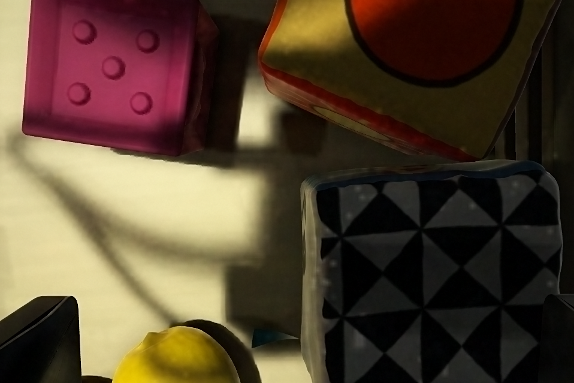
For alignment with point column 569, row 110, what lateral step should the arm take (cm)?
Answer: right: 9.4 centimeters
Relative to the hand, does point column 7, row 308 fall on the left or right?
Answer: left
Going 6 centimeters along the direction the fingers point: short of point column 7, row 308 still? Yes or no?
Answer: yes
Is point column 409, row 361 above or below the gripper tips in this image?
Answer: below
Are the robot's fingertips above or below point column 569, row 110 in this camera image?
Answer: below
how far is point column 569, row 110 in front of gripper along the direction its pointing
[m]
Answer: 0.075 meters
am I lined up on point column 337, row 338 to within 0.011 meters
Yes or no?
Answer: no
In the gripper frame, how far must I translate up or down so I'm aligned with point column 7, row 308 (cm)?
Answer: down: 4.7 centimeters
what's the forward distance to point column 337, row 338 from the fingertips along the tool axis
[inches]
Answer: 1.5 inches
